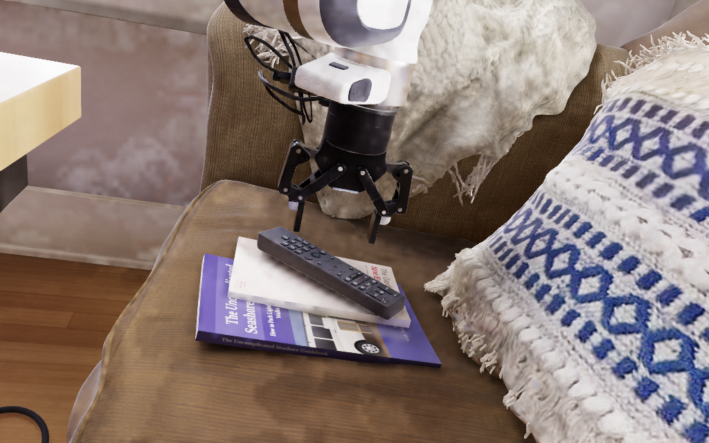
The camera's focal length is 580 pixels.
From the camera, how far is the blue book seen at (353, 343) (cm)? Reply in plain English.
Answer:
Depth: 54.9 centimetres.
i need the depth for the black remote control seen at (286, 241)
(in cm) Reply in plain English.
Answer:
Looks like 64.2 centimetres.
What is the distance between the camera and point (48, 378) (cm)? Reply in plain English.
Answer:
108.3 centimetres.
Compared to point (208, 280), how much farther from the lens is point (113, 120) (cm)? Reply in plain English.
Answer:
by 75.0 centimetres
